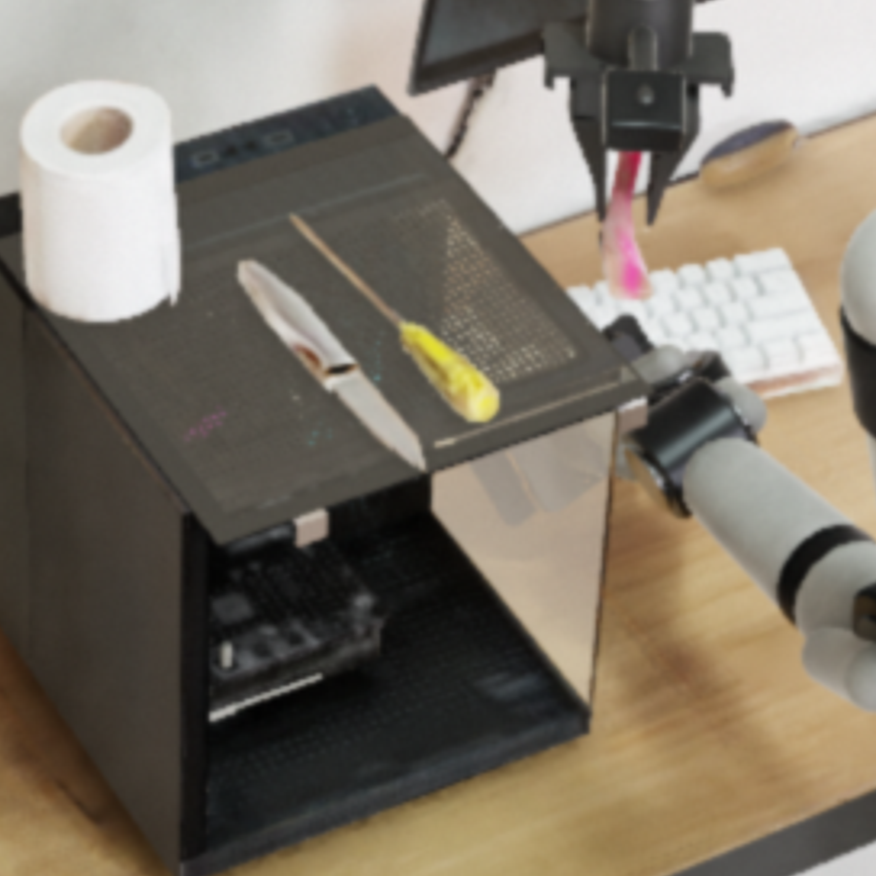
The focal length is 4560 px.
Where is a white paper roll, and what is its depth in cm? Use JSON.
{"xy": [120, 233], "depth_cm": 244.3}
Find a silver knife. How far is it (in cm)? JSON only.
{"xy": [330, 368], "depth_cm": 244.0}
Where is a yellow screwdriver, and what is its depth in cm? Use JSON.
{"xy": [475, 394], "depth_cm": 241.4}
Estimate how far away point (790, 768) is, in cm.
265.7
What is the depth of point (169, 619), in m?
2.431
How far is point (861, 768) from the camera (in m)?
2.660
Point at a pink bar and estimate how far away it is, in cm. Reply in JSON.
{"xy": [626, 268], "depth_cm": 246.8}
